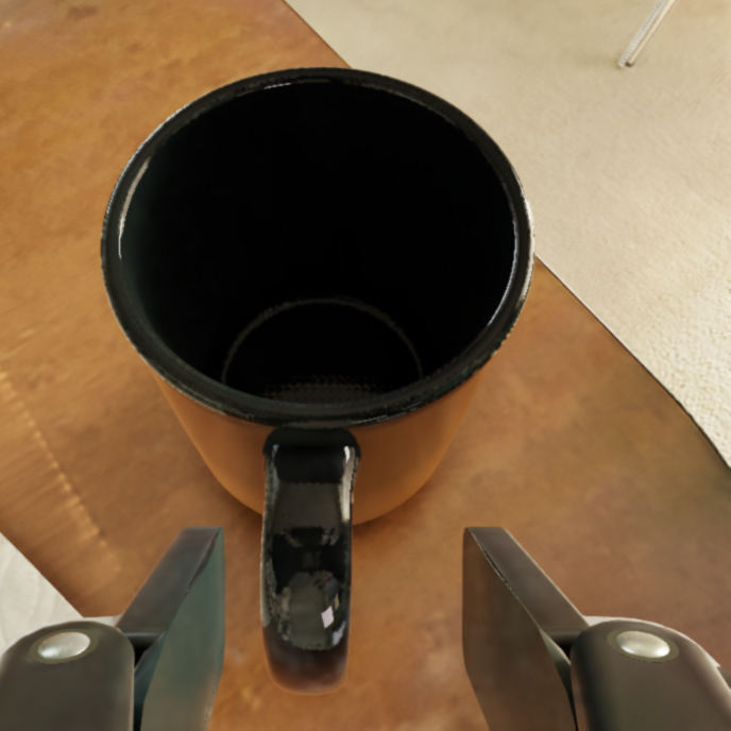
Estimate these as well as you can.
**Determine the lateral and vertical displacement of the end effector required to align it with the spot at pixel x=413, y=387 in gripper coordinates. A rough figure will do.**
right: 0.01m and up: 0.03m

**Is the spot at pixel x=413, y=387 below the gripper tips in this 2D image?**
no

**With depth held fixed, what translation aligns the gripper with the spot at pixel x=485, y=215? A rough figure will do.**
right: 0.03m and up: 0.06m

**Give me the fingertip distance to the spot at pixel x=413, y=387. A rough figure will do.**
0.03m

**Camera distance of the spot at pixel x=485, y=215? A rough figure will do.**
0.14m

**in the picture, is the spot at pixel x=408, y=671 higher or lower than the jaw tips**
lower

